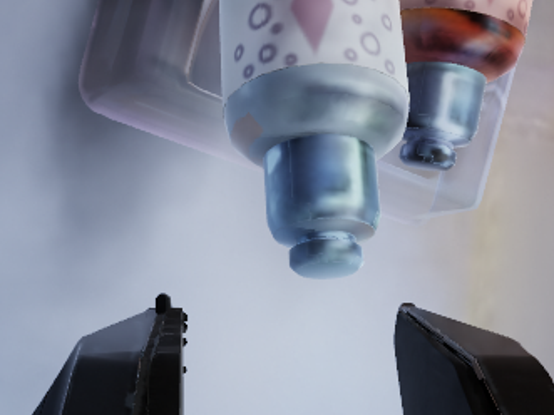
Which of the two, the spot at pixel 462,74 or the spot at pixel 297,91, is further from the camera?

The spot at pixel 462,74 is deeper.

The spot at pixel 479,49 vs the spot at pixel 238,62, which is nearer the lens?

The spot at pixel 238,62, it seems.

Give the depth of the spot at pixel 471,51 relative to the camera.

That's 5.9 inches.

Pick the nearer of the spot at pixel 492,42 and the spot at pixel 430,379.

Going with the spot at pixel 430,379.

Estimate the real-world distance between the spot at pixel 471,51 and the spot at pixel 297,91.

About 2.0 inches.

